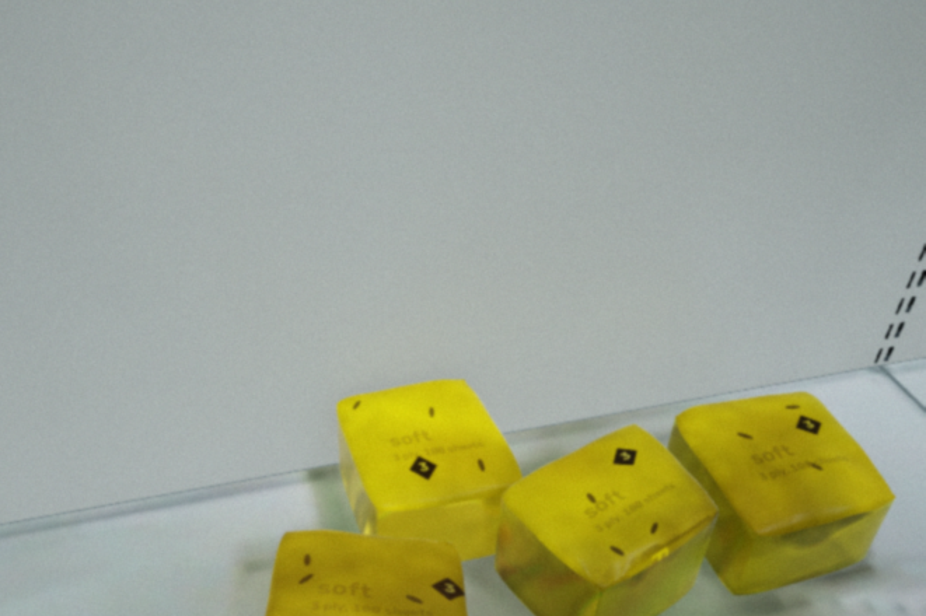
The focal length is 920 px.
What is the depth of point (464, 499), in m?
0.554
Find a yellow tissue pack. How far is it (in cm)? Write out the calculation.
Position in the image: (632, 536)
Endpoints: (519, 599), (688, 473)
Apparent size = √((688 − 519)² + (599 − 473)²) = 211 px
Physical size ≈ 12.7 cm
Depth = focal length × physical size ÷ apparent size = 920 × 12.7 ÷ 211 = 55.4 cm
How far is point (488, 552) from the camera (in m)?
0.592
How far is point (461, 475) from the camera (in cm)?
56.1
